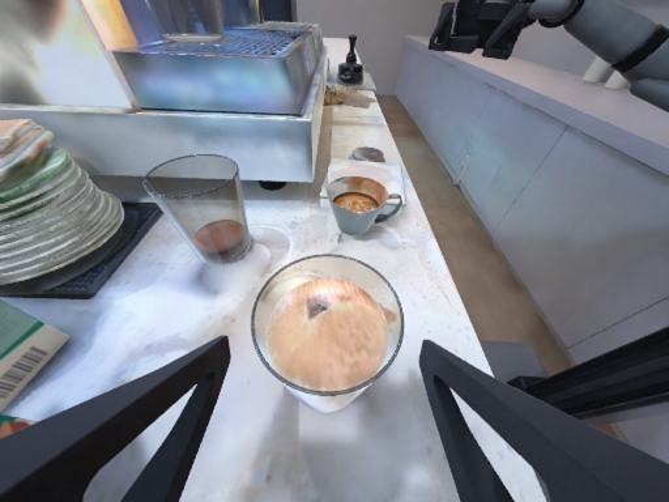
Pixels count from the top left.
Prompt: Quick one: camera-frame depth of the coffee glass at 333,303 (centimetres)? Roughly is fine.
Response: 15

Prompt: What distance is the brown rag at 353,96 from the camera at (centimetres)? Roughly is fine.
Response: 75

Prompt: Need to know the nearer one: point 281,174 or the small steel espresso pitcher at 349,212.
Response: small steel espresso pitcher at 349,212

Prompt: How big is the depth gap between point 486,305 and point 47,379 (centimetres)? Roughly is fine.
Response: 106

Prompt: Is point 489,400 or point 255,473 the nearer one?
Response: point 489,400

